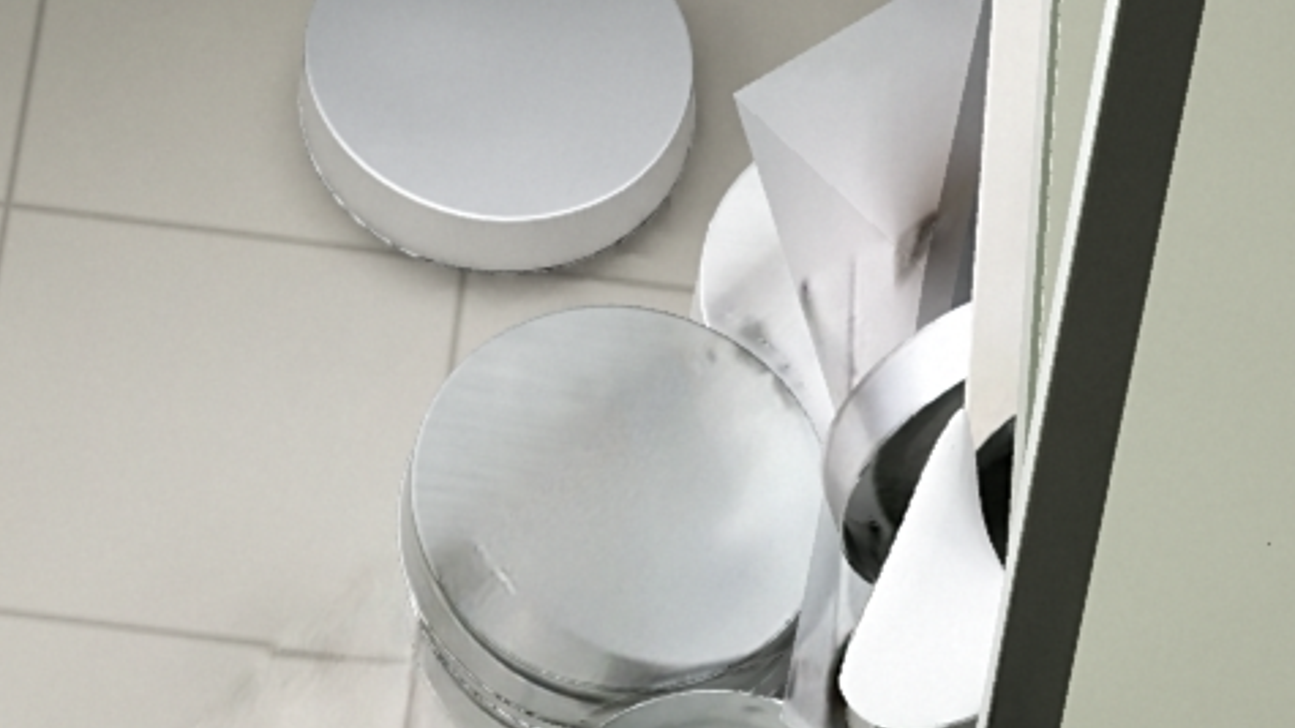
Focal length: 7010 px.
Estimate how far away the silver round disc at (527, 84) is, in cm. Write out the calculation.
True size ≈ 25.9 cm
Edge pixels: (300, 84), (692, 84)
Apparent size = 692 − 300 = 392 px
Distance = focal length × true size / apparent size = 7010 × 25.9 / 392 = 463.2 cm
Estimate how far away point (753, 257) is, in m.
4.483
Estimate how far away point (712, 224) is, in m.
4.492
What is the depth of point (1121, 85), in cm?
251.4
